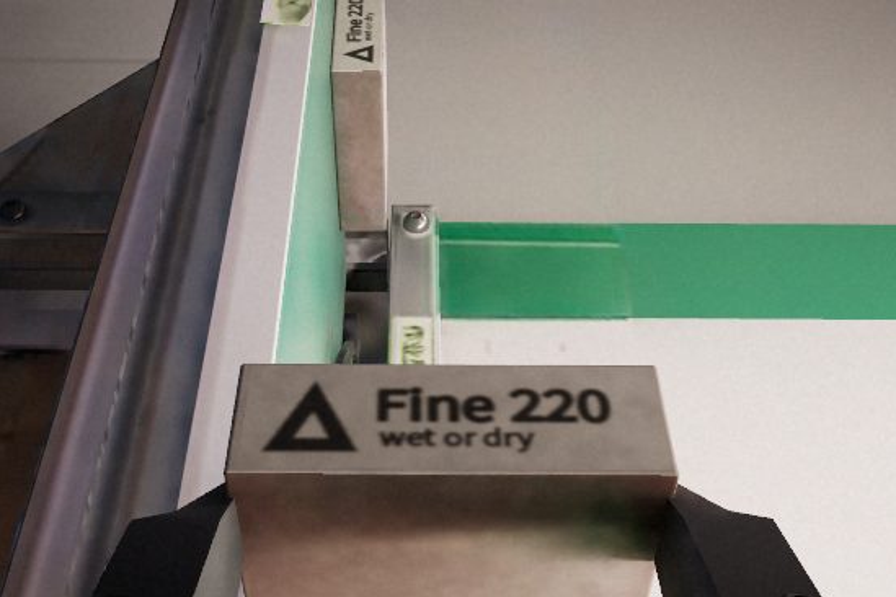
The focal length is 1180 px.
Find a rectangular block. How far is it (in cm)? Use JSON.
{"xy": [354, 150], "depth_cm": 57.3}
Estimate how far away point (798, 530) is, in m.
0.537
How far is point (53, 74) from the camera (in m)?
0.943
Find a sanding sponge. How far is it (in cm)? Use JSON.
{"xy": [519, 535], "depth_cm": 18.2}
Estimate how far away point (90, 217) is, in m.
0.675
